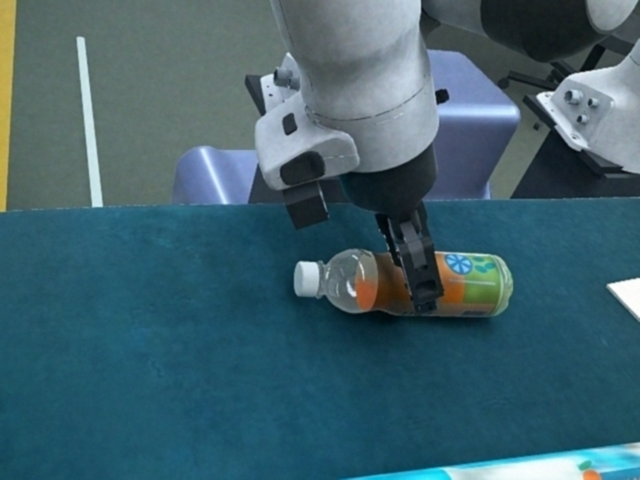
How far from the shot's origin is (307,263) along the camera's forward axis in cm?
55.1

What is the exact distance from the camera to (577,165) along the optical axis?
39.03 inches

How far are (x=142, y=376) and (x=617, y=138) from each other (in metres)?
0.79

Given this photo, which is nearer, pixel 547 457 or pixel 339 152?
pixel 339 152

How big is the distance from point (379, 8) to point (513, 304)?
40.6 centimetres

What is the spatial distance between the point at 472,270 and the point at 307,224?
0.673ft

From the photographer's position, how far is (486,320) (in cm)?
62.5

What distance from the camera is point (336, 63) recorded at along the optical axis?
364mm

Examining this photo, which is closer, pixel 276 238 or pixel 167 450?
pixel 167 450

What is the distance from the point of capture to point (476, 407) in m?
0.54

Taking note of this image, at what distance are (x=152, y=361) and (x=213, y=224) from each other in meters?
0.18

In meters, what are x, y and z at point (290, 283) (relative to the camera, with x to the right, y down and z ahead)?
(-0.028, 0.041, 0.589)

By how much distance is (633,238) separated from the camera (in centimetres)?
82.5

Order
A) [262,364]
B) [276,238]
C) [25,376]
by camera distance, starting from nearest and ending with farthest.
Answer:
[25,376] < [262,364] < [276,238]

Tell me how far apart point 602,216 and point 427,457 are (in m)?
0.51

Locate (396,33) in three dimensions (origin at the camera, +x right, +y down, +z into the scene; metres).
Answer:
(0.044, -0.118, 0.358)

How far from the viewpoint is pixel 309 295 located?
1.810 feet

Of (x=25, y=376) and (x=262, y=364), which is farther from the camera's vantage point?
(x=262, y=364)

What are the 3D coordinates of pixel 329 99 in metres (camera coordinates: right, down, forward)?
(0.006, -0.088, 0.391)

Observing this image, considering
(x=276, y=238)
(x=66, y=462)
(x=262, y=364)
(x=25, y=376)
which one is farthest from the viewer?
(x=276, y=238)

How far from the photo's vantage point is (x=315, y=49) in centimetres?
36.1

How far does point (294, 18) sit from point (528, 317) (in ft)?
1.40

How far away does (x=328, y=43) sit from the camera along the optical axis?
35.4cm
